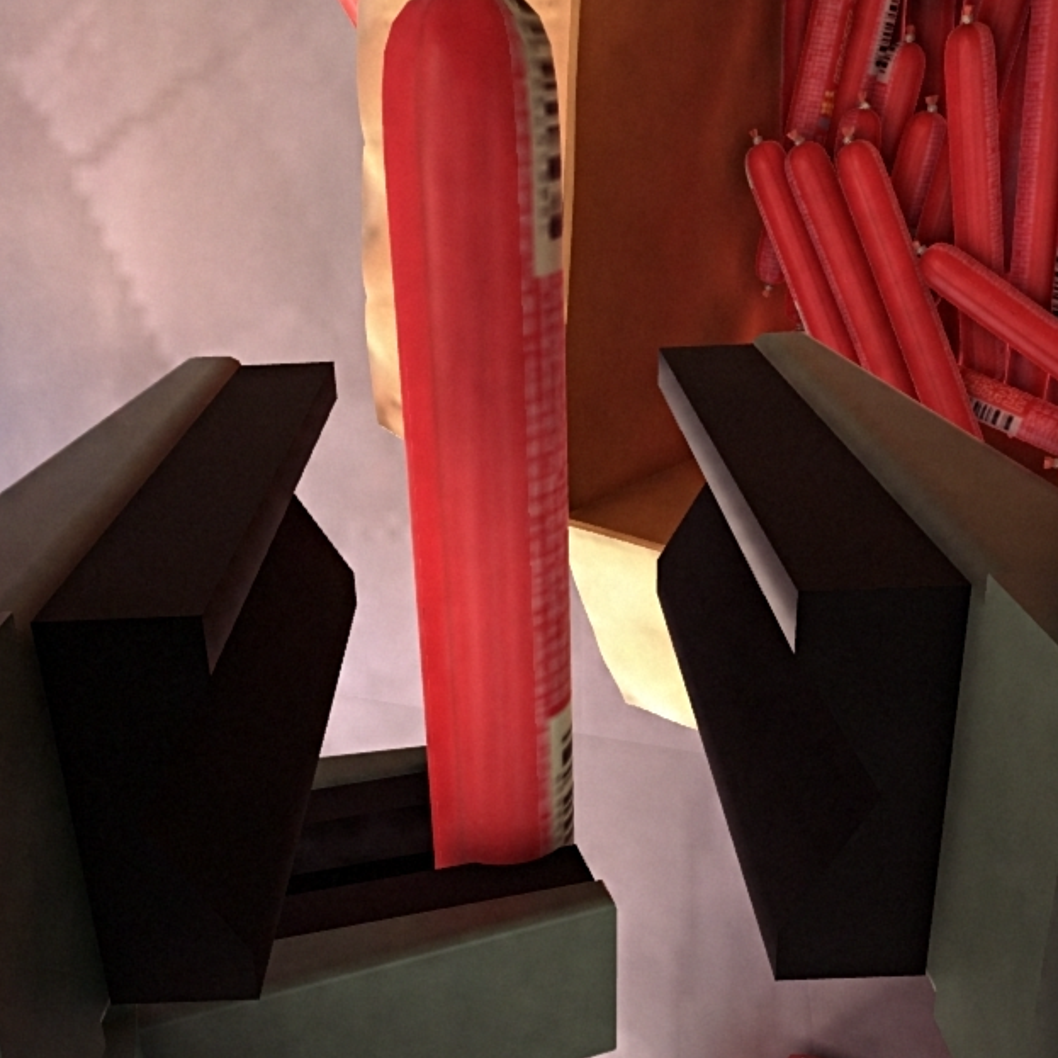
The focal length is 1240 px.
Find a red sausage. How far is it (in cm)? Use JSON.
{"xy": [464, 114], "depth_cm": 11.3}
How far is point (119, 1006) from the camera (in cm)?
12.2
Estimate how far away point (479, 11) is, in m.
0.11
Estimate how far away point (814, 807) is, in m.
0.06
